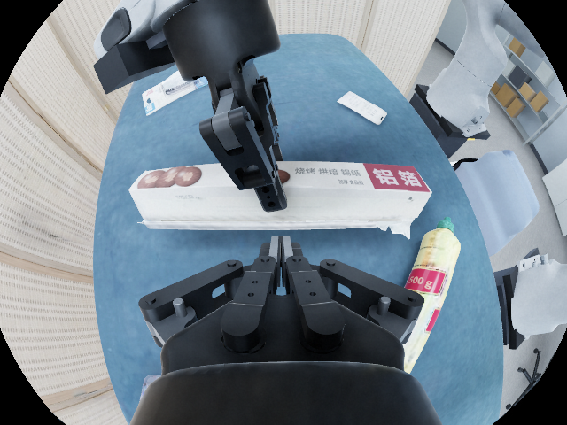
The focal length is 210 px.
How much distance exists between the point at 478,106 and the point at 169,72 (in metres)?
0.79

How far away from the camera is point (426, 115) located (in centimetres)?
40.3

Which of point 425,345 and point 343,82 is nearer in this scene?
point 425,345

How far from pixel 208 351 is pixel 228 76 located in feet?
0.43

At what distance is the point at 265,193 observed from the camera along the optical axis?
6.48 inches

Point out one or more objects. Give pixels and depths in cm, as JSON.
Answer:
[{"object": "white card", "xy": [356, 104], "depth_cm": 37.2}, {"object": "long white box", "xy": [165, 191], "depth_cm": 18.2}]

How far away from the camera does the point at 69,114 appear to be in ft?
1.63

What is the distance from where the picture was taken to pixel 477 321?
21.8 centimetres

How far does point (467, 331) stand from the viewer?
0.704 feet

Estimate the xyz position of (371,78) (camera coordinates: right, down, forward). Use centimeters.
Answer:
(22.2, -33.8, 42.5)

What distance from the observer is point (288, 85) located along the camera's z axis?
1.308 ft

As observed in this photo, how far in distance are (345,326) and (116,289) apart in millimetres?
343

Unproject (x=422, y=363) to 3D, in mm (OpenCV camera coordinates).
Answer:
(203, 221, 205)

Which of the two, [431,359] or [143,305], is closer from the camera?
[143,305]

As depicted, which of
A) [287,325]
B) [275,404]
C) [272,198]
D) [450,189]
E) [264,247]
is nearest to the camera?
[275,404]

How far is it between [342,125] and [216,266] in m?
0.34

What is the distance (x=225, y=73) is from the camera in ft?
0.33

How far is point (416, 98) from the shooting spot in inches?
16.39
